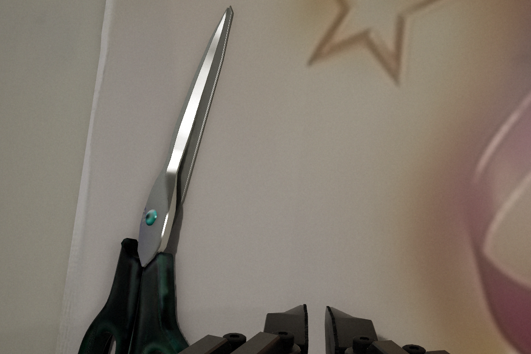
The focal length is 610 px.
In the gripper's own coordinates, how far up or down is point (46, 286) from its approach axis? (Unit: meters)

0.022 meters down

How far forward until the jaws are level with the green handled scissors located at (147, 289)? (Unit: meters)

about 0.062 meters

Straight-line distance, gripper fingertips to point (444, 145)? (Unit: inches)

about 3.3 inches

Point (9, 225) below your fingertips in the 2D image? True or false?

false

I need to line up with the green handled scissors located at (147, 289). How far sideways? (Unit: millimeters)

80 millimeters to the left

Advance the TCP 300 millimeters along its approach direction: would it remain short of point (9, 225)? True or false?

false

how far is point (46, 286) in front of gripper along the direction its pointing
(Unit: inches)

about 4.4 inches

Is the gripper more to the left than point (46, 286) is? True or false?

false

